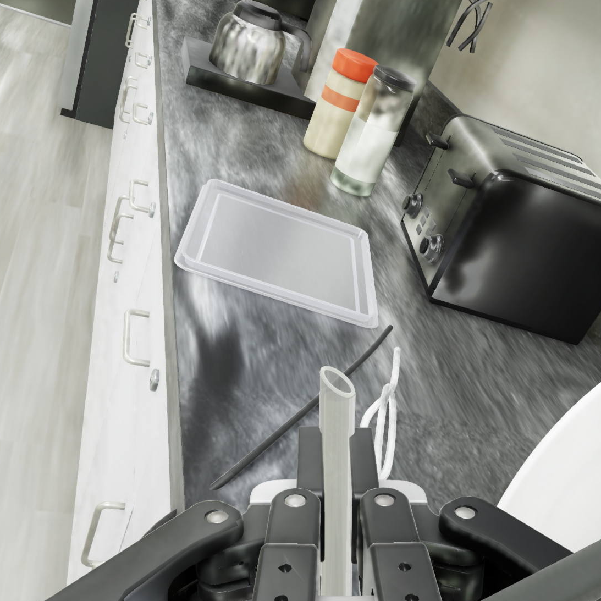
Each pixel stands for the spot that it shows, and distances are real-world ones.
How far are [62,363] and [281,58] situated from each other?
3.322 ft

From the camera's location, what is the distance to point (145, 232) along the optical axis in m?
1.150

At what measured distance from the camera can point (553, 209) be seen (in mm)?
866

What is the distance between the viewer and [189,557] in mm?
156

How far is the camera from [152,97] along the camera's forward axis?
1521 mm

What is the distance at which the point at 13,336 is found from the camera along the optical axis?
1.962m

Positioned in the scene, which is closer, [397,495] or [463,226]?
[397,495]

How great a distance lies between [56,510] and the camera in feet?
5.051

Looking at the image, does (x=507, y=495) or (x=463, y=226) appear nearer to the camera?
(x=507, y=495)

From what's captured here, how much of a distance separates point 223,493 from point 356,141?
2.393 feet

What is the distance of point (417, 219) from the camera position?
41.30 inches

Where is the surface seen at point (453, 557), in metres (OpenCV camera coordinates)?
(0.035, 0.058, 0.163)

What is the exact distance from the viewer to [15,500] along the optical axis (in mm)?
1527

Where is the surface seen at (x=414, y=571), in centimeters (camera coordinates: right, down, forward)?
(2.2, 5.3, 14.0)

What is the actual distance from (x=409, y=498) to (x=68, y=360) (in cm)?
189.2

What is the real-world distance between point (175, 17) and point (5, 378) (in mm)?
977
